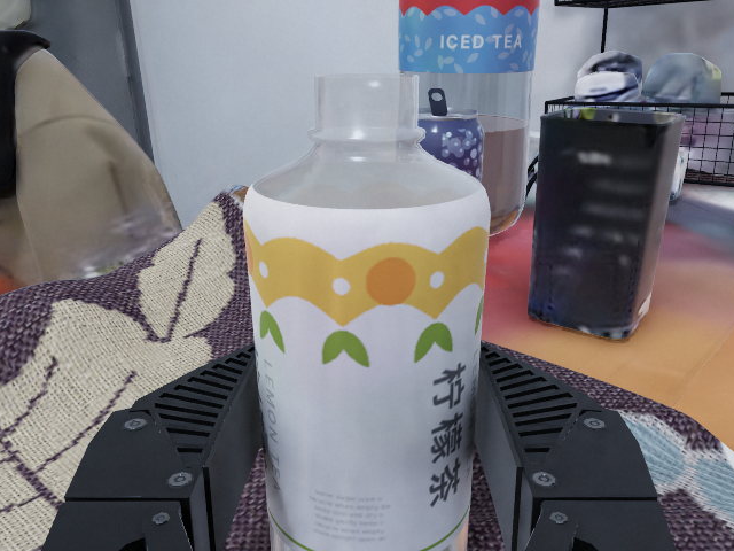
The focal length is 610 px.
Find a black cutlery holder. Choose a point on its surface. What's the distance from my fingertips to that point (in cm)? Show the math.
Where the fingertips would meet: at (369, 375), depth ≈ 19.7 cm
Black cutlery holder: at (591, 229), depth ≈ 34.3 cm
Forward = object depth - fingertip depth = 34.3 - 19.7 = 14.6 cm
Right of the fingertips ≈ 12.2 cm
Down from the fingertips ≈ -5.8 cm
Distance = sqrt(forward^2 + right^2 + down^2) = sqrt(14.6^2 + 12.2^2 + (-5.8)^2) = 19.9 cm
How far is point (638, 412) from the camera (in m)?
0.27
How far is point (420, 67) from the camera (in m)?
0.47
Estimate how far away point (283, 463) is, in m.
0.16
